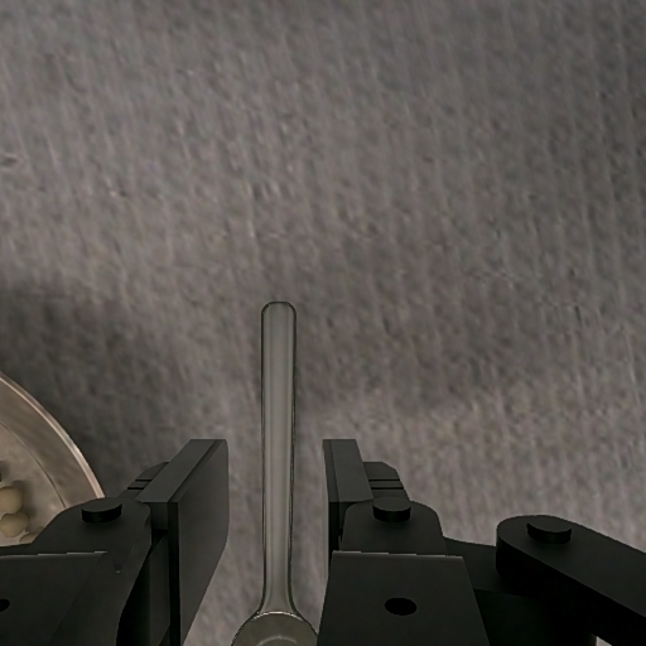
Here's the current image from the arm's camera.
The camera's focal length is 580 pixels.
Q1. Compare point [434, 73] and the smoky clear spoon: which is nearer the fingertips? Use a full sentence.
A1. Considering point [434, 73] and the smoky clear spoon, the one nearest the gripper tips turns out to be the smoky clear spoon.

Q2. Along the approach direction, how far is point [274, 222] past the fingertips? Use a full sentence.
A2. The fingertips would come level with point [274, 222] after a forward move of 5.6 centimeters.

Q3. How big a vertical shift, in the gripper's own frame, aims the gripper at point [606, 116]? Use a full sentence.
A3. Seen from the wrist camera, point [606, 116] sits off the gripper axis vertically, at 8.9 centimeters up.

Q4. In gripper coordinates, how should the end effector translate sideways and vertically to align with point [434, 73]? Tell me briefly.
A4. Move 4.1 centimeters right and 10.0 centimeters up.

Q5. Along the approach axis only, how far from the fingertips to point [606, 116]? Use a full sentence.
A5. The approach-axis offset between the TCP and point [606, 116] is 5.6 centimeters.

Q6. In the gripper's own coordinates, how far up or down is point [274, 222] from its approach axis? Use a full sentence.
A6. The vertical component of point [274, 222]'s offset from the gripper axis, in the wrist image, is 5.9 centimeters up.

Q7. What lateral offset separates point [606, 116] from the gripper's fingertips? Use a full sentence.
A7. The TCP must translate sideways to align with point [606, 116], by 8.9 centimeters right.

